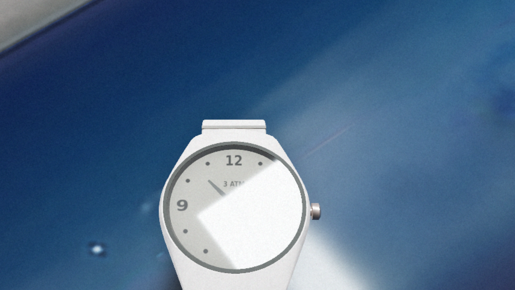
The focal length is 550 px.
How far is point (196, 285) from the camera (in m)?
0.12
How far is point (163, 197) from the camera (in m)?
0.12
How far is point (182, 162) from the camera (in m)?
0.13
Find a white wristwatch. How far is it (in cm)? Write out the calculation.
Pixel: (220, 245)
Edges: (159, 215), (320, 215)
Apparent size = 320 − 159 = 161 px
True size ≈ 3.6 cm
Distance = focal length × true size ÷ apparent size = 550 × 3.6 ÷ 161 = 12.3 cm
